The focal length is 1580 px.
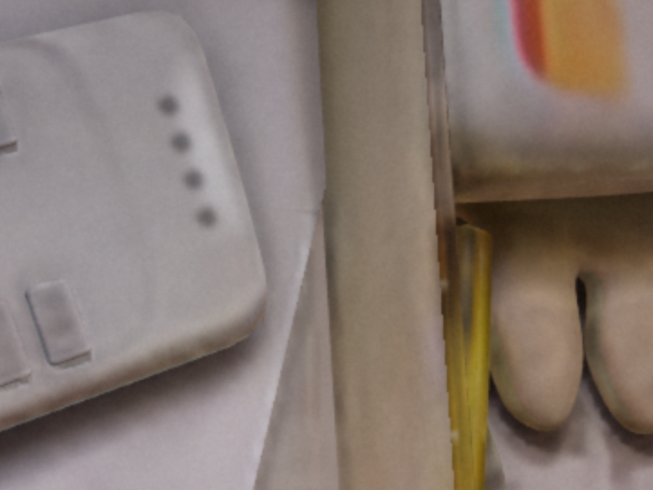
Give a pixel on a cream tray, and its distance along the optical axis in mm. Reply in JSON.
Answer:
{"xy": [368, 0], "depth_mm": 256}

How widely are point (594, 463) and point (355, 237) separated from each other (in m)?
0.065

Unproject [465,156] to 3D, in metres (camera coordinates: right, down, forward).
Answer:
(0.021, -0.013, 0.239)

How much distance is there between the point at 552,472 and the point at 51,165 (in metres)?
0.107

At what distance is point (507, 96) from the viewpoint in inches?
9.44

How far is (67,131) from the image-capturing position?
236 millimetres

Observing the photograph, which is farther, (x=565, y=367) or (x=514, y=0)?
(x=565, y=367)

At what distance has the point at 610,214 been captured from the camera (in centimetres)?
28.3

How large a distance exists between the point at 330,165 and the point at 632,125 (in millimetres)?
52

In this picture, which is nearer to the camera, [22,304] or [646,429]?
[22,304]

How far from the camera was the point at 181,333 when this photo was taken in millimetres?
240

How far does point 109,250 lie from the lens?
0.236 meters

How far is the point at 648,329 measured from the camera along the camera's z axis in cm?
28.2

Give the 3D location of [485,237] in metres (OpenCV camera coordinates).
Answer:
(0.026, -0.001, 0.259)

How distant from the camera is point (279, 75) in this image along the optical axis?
0.271 m

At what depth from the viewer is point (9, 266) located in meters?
0.228

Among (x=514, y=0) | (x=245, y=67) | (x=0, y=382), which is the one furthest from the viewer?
(x=245, y=67)

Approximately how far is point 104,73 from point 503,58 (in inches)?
2.40
